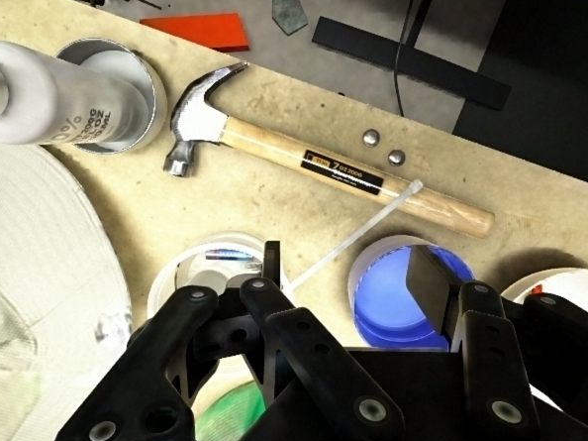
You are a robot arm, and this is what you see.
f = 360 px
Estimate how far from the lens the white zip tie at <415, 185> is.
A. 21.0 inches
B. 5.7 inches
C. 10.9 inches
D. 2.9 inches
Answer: C
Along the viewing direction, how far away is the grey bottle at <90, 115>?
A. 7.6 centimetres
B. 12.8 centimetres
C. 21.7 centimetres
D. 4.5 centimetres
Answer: C
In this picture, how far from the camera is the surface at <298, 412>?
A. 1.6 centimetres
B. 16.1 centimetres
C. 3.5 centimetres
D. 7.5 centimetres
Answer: D
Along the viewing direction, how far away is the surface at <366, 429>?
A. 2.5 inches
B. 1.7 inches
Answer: A
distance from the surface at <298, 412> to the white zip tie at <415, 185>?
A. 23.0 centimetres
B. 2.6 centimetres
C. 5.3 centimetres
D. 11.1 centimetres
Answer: A
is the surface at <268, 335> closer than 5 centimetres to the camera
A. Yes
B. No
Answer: B
